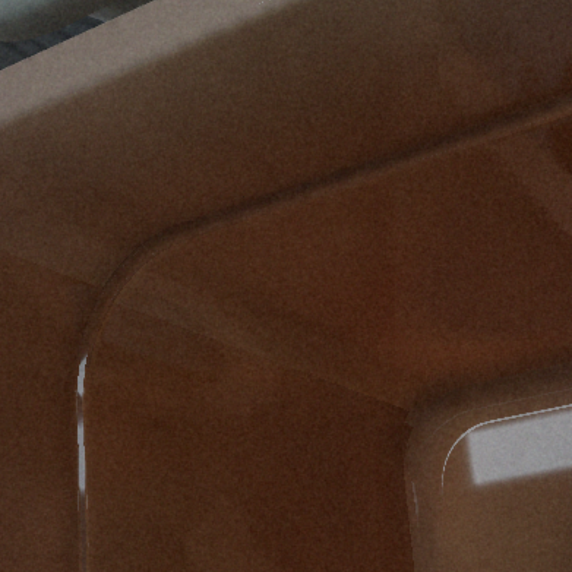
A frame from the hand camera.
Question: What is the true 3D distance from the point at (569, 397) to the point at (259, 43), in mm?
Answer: 165 mm.

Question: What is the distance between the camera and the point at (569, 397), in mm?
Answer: 304 mm.

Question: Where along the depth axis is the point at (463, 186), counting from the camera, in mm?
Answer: 213 mm.

